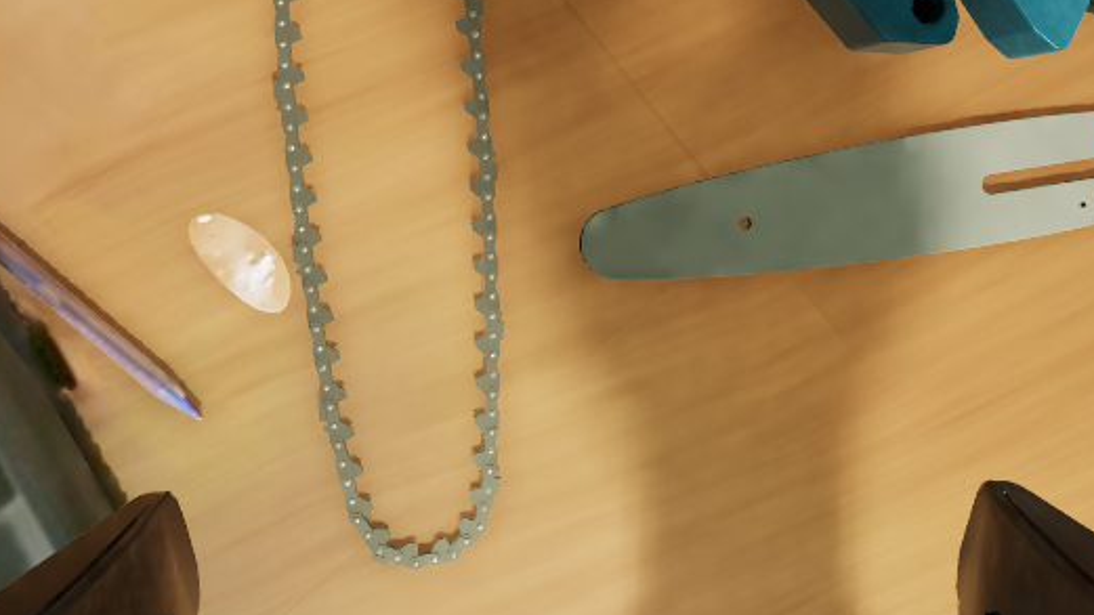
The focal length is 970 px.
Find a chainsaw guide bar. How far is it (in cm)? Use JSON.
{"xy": [807, 200], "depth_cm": 31.3}
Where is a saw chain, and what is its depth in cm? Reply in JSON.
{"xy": [339, 393], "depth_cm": 30.5}
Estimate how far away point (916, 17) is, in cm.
23.7
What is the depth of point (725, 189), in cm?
31.0
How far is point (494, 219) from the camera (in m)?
0.304
